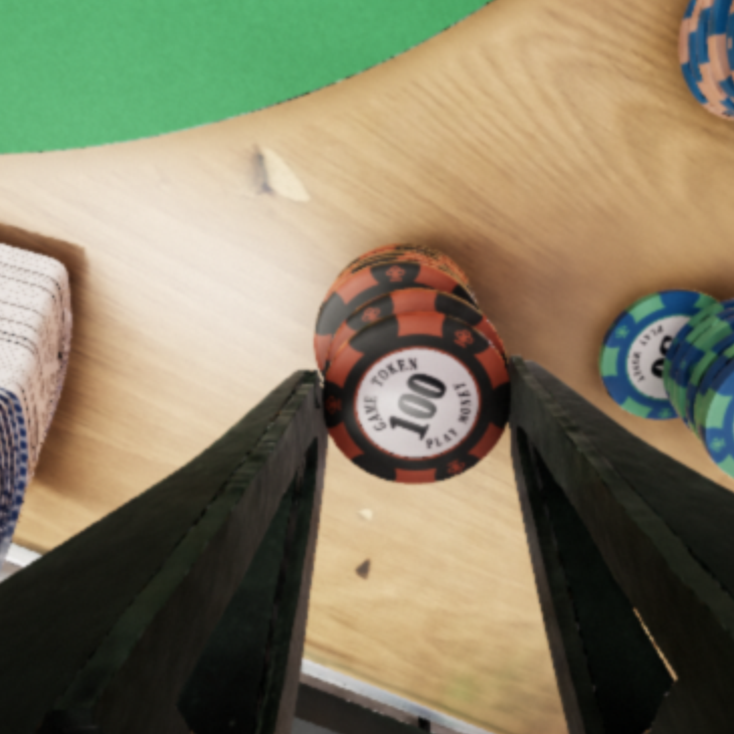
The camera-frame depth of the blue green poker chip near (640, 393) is 122 mm.
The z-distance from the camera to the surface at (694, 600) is 38 mm.
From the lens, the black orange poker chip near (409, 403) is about 95 mm away.
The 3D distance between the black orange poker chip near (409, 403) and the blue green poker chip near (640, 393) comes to 74 mm.
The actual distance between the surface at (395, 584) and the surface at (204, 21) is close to 172 mm.
